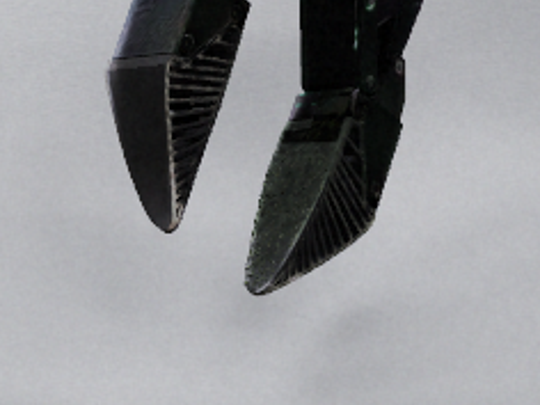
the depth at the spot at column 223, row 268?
1.53 m.
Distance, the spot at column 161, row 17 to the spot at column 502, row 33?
0.27 m.
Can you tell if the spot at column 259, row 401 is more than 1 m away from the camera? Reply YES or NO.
YES.
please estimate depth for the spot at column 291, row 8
1.70 m.
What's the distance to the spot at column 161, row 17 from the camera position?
1.43 m.
